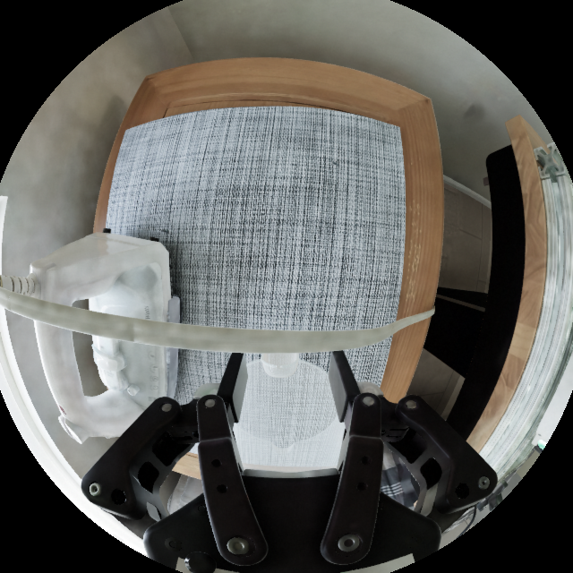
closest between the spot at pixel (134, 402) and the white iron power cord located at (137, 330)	The white iron power cord located at (137, 330).
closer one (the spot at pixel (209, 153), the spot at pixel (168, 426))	The spot at pixel (168, 426).
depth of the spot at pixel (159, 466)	5.0 cm.
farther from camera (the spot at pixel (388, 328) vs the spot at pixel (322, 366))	The spot at pixel (322, 366).
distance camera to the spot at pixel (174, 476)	49.6 cm.
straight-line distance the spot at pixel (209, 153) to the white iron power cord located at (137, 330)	19.5 cm.
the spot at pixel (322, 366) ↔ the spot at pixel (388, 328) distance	13.2 cm.
